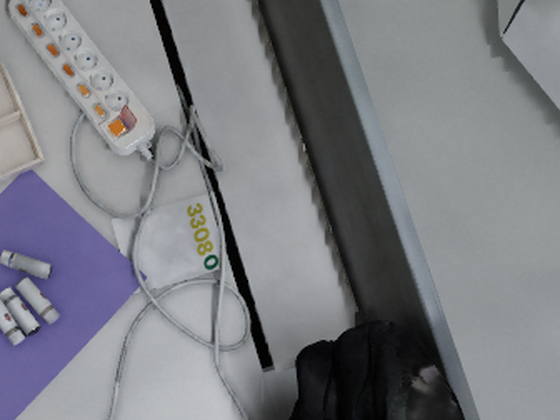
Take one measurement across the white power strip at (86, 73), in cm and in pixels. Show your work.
Actual span ≈ 7.8 cm
Endpoints: (66, 90), (106, 59)
Span in pixels = √((106 − 66)² + (90 − 59)²) = 51 px
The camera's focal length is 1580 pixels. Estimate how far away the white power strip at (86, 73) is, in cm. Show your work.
Distance = focal length × actual span ÷ span in pixels = 1580 × 7.8 ÷ 51 = 241.6 cm
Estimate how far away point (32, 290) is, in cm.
235.2
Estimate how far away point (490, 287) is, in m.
2.423
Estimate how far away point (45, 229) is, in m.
2.406
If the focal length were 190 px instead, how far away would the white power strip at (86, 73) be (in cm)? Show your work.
Distance = focal length × actual span ÷ span in pixels = 190 × 7.8 ÷ 51 = 29.1 cm
